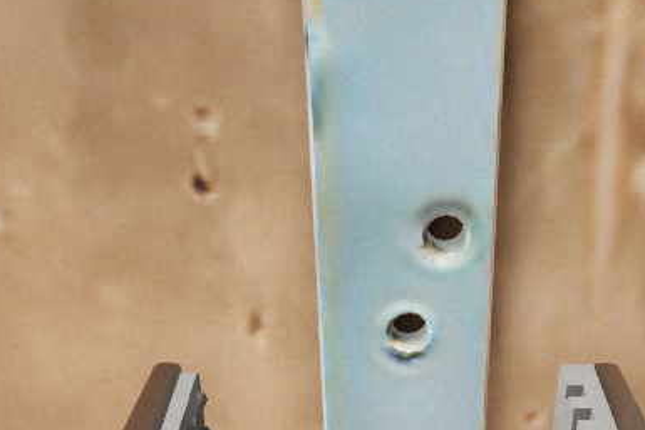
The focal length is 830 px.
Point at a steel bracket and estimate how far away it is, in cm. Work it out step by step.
Position in the image: (434, 96)
Edges: (312, 192), (497, 192)
Span in pixels = 497 - 312 = 185 px
True span ≈ 2.6 cm
Depth = focal length · true span / span in pixels = 830 · 2.6 / 185 = 11.7 cm
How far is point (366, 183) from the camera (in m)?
0.115
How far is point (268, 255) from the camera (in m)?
0.125
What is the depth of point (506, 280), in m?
0.126
